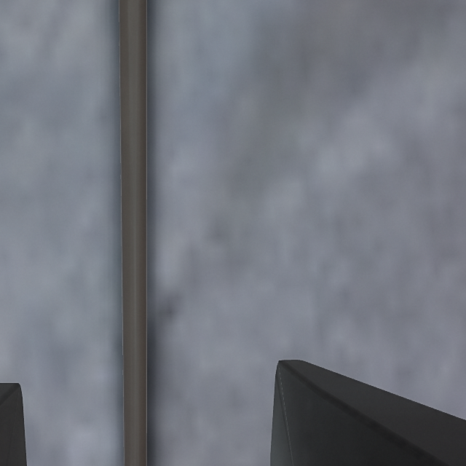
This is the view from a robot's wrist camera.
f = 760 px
sideways offset of the chopstick from fingertips (m; positive means right): -0.002
fingertip distance (the spot at pixel [384, 231]) (m): 0.086
tool tip to the chopstick along axis (m): 0.068
the spot at pixel [349, 9] gripper-relative location (m; count right and down and forward as positive): +0.040, -0.039, +0.085
